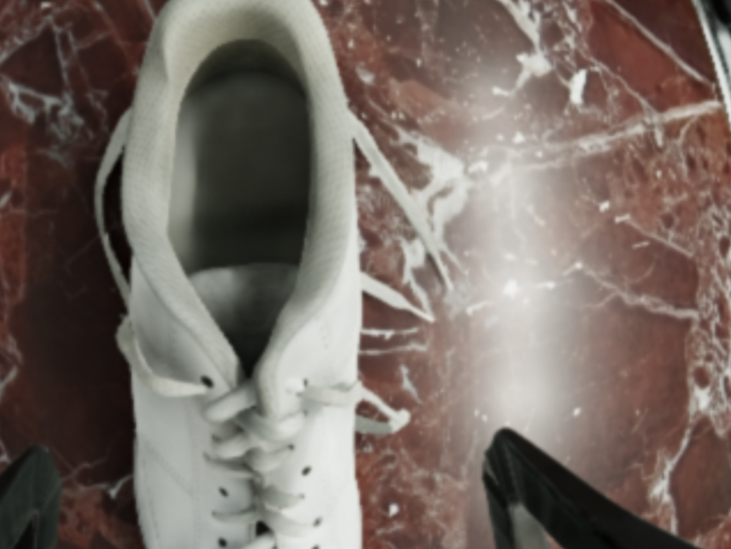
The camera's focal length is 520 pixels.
From this vantage point, how far off is the white shoelace located at column 400, row 187? -> 251 mm
Depth reading at the white shoe located at column 259, row 287? -> 165 mm
depth of the spot at column 448, row 116 relative to the spot at column 210, row 174, how much more -> 74 mm
camera to the spot at column 21, row 307 distance pls -> 211 mm
The spot at column 413, row 224 further away than the spot at column 24, row 460? -> yep
